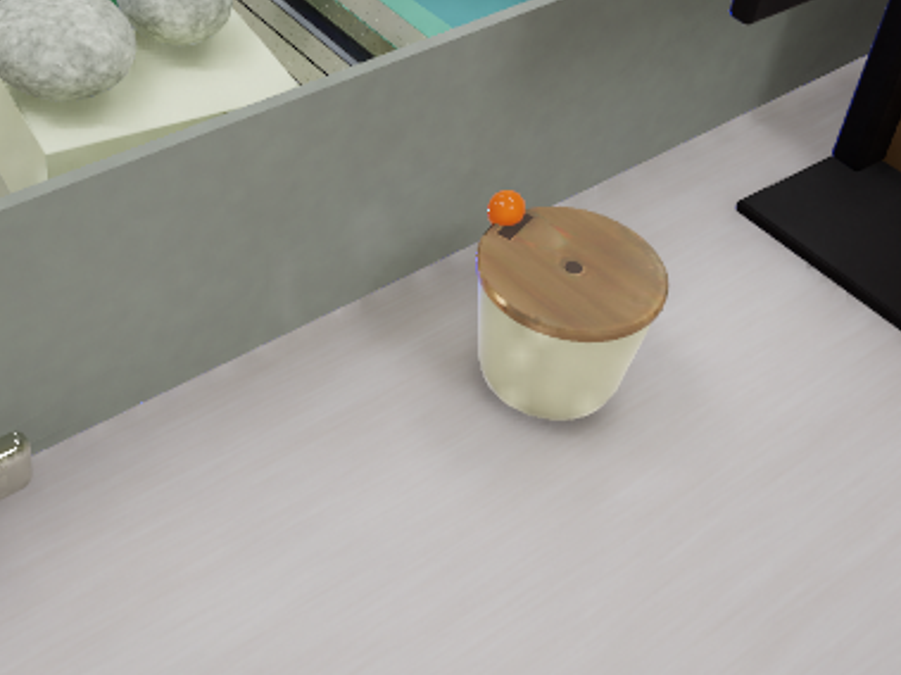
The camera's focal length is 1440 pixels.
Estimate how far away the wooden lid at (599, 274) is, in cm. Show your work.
Actual span ≈ 10.2 cm
Opposite edges: (478, 274), (668, 274)
Span in the image = 668 − 478 = 190 px
Distance = focal length × actual span / span in the image = 1440 × 10.2 / 190 = 77.3 cm
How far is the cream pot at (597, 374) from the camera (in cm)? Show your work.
Actual span ≈ 8.0 cm
Opposite edges: (478, 341), (622, 377)
Span in the image = √((622 − 478)² + (377 − 341)²) = 148 px
Distance = focal length × actual span / span in the image = 1440 × 8.0 / 148 = 77.8 cm
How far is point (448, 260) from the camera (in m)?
0.89
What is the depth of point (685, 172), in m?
0.98
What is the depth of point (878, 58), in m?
0.93
